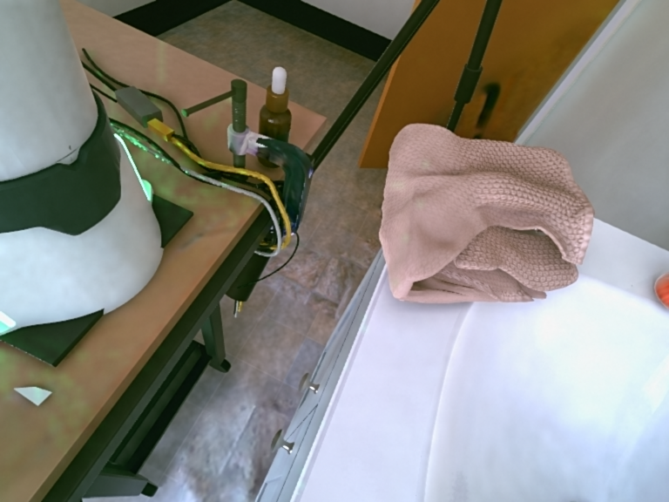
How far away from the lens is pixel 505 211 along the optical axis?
12.62 inches

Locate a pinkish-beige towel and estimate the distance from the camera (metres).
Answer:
(453,236), 0.274 metres

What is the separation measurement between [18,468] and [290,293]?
1032 millimetres

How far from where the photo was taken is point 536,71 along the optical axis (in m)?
1.47

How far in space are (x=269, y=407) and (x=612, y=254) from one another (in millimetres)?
936

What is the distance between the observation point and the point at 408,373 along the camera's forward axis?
0.834 feet

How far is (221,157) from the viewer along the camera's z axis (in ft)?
1.33

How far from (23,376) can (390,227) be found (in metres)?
0.30

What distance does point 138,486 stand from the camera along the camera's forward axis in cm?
75.1

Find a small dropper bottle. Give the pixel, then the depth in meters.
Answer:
[274, 111], 0.353 meters

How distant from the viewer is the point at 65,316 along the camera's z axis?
26.4 cm

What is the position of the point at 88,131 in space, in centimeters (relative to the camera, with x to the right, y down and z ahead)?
(-14.4, -7.0, 20.0)

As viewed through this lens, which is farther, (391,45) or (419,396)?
(391,45)

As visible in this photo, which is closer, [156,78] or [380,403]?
[380,403]

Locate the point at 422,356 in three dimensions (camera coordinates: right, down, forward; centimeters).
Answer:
(6.8, 8.1, 26.5)

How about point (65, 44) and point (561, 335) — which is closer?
point (65, 44)

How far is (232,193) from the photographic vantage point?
1.243ft

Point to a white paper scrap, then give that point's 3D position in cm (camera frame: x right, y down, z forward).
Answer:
[29,391], at (-21.4, 9.9, 24.0)

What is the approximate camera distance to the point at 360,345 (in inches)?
10.18

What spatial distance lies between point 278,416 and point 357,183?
1.08 m
